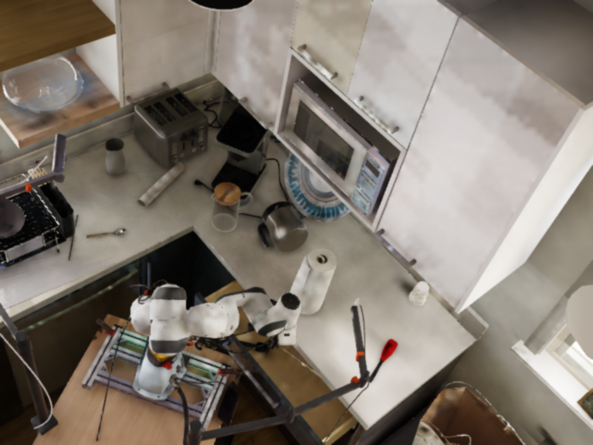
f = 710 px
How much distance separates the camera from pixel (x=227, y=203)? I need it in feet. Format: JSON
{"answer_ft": 9.5}
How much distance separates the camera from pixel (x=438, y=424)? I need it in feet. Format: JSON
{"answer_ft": 9.2}
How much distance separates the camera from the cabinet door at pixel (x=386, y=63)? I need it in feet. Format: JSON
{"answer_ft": 7.0}
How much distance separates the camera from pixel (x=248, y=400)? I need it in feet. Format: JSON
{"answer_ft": 11.7}
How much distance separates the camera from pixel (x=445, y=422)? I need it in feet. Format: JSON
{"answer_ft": 9.3}
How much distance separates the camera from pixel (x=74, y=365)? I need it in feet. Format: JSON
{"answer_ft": 10.7}
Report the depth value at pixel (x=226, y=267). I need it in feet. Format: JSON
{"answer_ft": 9.8}
